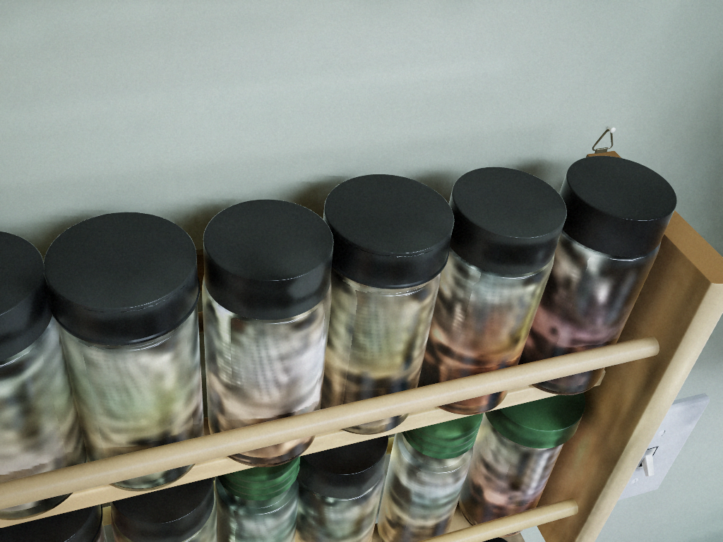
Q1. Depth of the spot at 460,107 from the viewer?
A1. 336 millimeters

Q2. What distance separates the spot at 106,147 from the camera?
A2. 292 millimeters

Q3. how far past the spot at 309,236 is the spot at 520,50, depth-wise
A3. 47 millimeters

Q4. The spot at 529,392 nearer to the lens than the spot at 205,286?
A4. no

